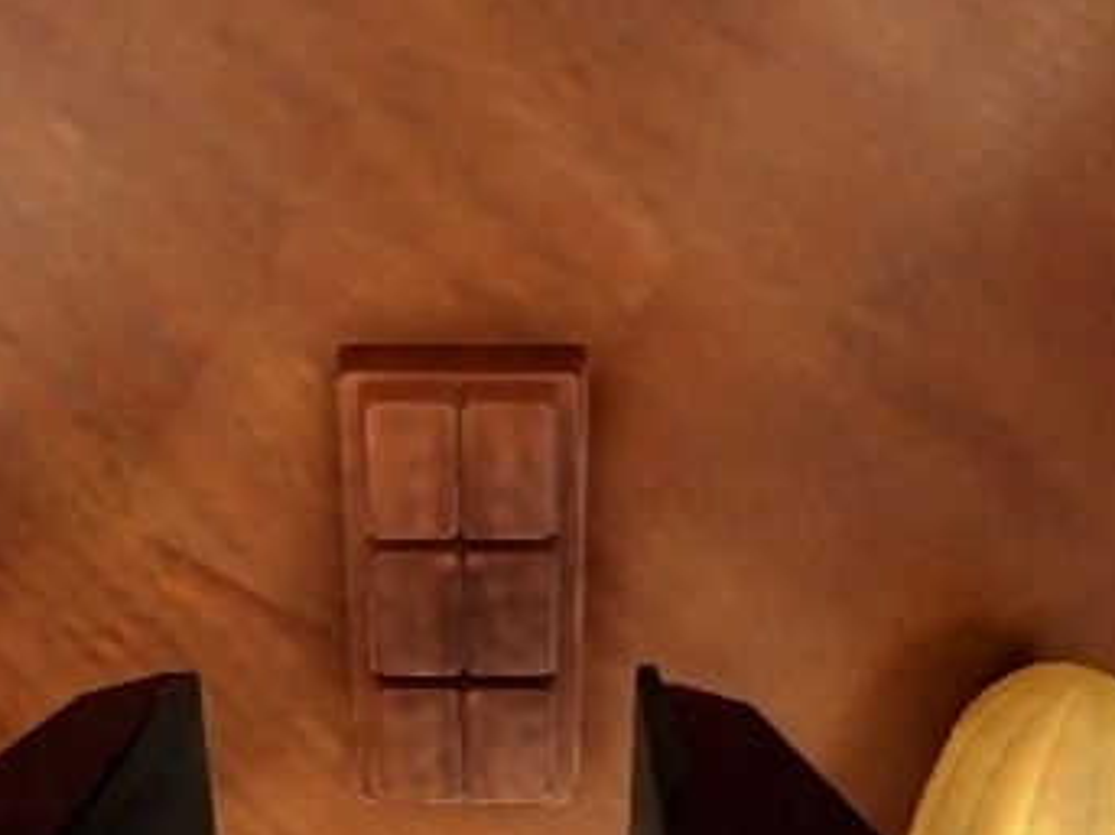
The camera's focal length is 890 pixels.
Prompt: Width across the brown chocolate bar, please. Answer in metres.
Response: 0.031 metres

